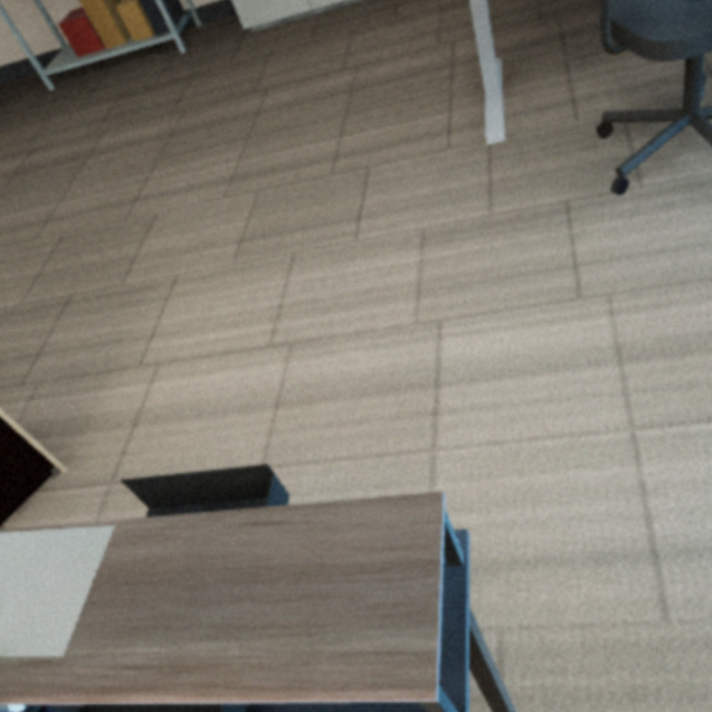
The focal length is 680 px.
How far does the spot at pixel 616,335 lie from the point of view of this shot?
1.85 meters
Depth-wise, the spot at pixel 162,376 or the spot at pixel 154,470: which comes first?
The spot at pixel 154,470
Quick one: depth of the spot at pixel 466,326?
2.07 meters
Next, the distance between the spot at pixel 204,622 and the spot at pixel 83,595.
0.16 meters
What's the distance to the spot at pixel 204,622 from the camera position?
0.63 meters
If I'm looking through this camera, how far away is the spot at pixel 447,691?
0.63 meters
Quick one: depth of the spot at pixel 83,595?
0.70 meters
